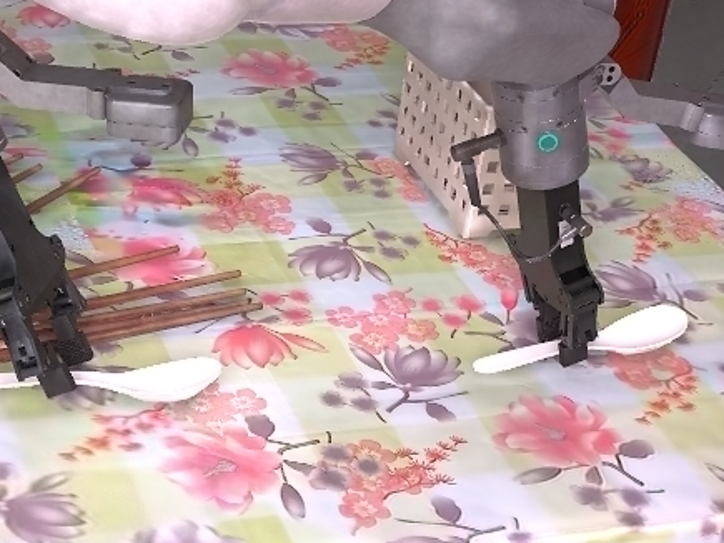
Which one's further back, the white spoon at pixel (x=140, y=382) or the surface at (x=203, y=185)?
The surface at (x=203, y=185) sits farther back.
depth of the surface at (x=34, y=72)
The depth is 1.10 metres.
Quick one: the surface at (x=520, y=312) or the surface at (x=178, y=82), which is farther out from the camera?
The surface at (x=520, y=312) sits farther back.
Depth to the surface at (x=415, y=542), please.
Around 1.12 metres.
